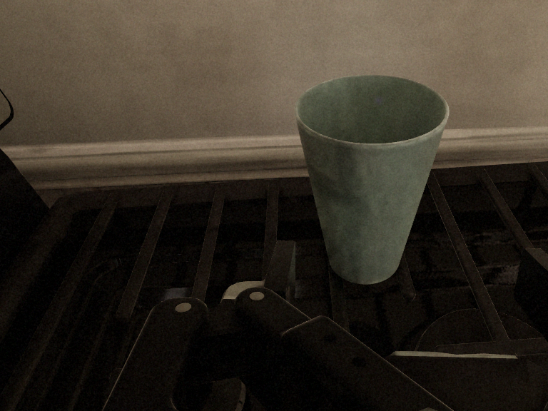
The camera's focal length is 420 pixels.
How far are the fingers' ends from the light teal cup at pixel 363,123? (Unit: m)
The light teal cup at pixel 363,123 is 0.144 m away.
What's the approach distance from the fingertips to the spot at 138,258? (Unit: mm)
That'd be 141 mm.
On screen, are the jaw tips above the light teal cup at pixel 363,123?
No.
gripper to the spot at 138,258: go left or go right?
Left, as far as I can tell.
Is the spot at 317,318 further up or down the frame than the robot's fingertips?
In the frame, the spot at 317,318 appears further down.
